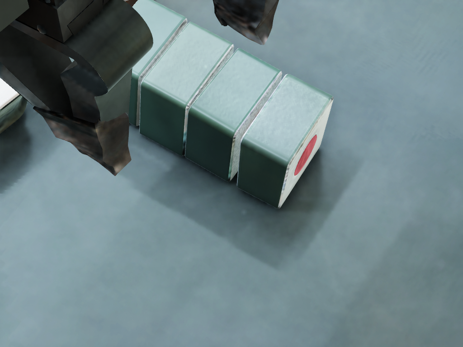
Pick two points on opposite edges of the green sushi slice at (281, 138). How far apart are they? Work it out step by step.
Real size ≈ 5.1 cm
Endpoints: (247, 193), (315, 87)
Size in the image = √((315 - 247)² + (193 - 87)²) = 126 px
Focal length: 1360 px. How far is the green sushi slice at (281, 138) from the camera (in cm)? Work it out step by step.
Distance = focal length · real size / size in the image = 1360 · 5.1 / 126 = 55.0 cm
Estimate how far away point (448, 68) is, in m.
0.59
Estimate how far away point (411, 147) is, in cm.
56.6
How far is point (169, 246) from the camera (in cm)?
53.5
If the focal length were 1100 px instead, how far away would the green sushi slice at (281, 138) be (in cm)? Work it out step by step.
Distance = focal length · real size / size in the image = 1100 · 5.1 / 126 = 44.5 cm
